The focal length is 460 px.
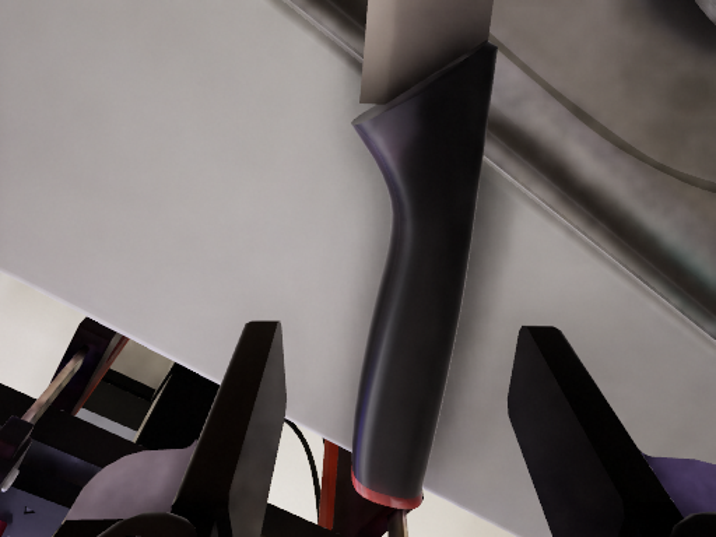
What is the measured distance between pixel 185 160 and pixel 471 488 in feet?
0.467

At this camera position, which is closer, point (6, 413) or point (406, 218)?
point (406, 218)

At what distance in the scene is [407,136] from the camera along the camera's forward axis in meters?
0.092

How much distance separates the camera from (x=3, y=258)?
12.2 cm

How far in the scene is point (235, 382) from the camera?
0.219 feet

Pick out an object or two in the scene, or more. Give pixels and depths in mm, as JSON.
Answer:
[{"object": "kitchen knife", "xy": [411, 76], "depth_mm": 94}]

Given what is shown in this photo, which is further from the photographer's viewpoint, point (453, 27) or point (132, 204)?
point (132, 204)

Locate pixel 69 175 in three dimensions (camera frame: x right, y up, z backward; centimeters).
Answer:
(-7.0, 2.3, -11.2)

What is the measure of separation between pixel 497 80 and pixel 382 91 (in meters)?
0.155

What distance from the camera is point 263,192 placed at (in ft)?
0.374

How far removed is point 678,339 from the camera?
5.30 inches

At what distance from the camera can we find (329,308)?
0.129 meters

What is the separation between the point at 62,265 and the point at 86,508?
0.295ft

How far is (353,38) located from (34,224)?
0.307 ft

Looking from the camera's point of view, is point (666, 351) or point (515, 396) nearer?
point (515, 396)

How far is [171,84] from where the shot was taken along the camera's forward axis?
103 millimetres

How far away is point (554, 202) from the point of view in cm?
13.4

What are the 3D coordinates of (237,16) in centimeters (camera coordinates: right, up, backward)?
(-2.5, 5.3, -9.7)
